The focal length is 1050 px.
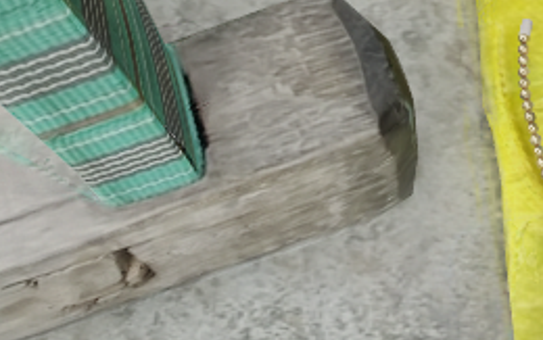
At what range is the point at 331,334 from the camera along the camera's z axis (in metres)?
0.470

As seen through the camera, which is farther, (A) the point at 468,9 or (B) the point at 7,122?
(A) the point at 468,9

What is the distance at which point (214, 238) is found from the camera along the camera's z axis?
453 millimetres

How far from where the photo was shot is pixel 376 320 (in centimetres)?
46.9

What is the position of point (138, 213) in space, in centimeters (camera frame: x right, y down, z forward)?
(-5.2, 1.7, 42.0)

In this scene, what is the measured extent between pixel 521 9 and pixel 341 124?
0.457 ft

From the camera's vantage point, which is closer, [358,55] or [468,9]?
[358,55]

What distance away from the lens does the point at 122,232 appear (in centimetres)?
42.3

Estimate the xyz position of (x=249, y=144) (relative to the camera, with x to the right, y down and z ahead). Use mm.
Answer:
(-9, -10, 421)

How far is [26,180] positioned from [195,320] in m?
0.104

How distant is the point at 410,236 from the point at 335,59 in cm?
10.1

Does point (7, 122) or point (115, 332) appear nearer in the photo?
point (7, 122)

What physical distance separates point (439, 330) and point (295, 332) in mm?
64

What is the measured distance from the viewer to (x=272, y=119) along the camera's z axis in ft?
1.386

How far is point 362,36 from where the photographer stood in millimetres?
435

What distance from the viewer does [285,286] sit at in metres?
0.484

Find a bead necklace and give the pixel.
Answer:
(523, 69)

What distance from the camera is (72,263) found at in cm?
43.6
